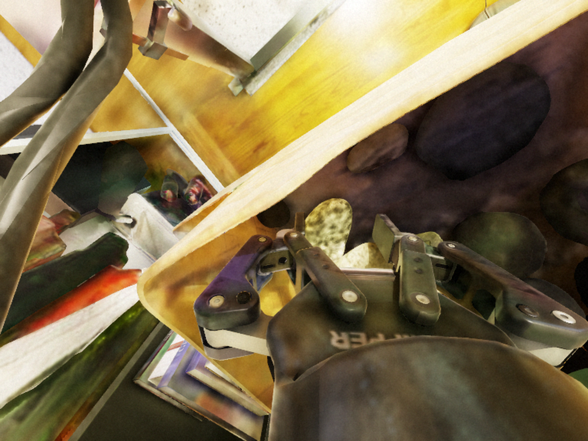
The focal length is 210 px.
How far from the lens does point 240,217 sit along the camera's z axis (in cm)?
7.1

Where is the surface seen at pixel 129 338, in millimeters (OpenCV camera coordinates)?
(-669, 476, 832)

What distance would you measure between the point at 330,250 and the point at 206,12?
1587 millimetres

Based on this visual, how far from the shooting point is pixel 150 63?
1288 millimetres

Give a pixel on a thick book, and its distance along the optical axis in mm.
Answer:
(229,415), 337 mm

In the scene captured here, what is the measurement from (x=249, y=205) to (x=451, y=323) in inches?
3.20

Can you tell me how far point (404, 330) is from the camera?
69mm

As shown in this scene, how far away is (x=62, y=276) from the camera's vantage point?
718 millimetres

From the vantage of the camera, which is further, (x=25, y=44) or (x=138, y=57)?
(x=138, y=57)

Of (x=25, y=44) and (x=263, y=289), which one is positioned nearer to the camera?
(x=263, y=289)

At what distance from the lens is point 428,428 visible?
2.9 centimetres

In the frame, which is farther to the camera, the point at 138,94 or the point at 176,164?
the point at 176,164

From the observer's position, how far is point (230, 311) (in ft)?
0.24

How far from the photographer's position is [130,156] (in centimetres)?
148.9

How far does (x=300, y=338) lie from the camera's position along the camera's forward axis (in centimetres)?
6.6

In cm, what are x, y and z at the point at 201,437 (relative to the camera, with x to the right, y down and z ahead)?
(-17.8, 41.9, 39.6)

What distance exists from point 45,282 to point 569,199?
3.834 ft

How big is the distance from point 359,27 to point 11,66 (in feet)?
5.05
